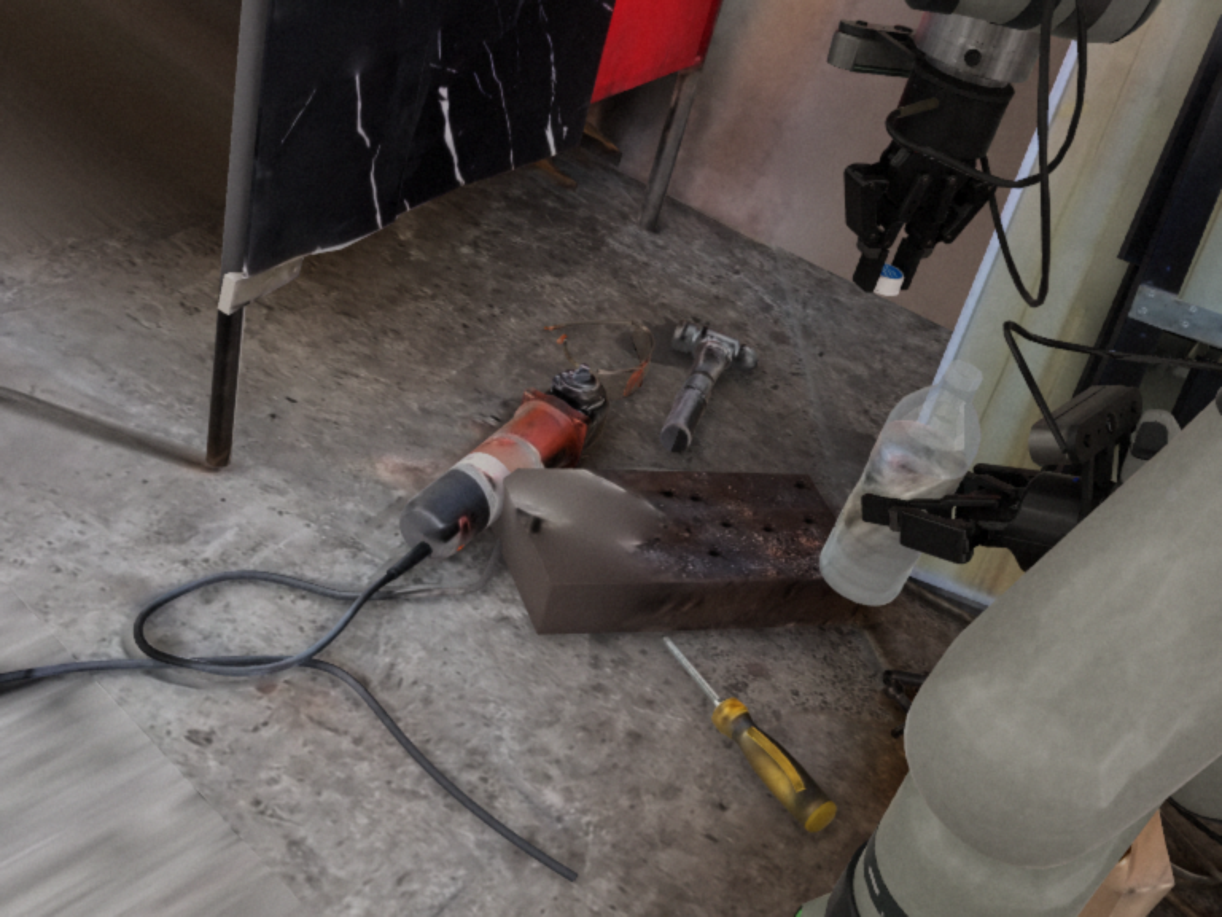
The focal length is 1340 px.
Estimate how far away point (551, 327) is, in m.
1.491
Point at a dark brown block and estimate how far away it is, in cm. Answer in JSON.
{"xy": [657, 556], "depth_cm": 112.7}
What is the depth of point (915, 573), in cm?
127.7
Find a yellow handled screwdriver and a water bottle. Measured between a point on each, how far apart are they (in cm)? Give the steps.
Yellow handled screwdriver: pixel (801, 804), depth ≈ 98.7 cm
Water bottle: pixel (866, 558), depth ≈ 104.7 cm
Offset across the image ≈ 18.7 cm
Depth offset = 104.7 − 98.7 = 6.0 cm
Straight-line distance = √(offset across the image² + depth offset²) = √(18.7² + 6.0²) = 19.6 cm
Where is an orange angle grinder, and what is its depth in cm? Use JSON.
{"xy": [537, 430], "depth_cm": 121.6}
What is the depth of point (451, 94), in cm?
115.5
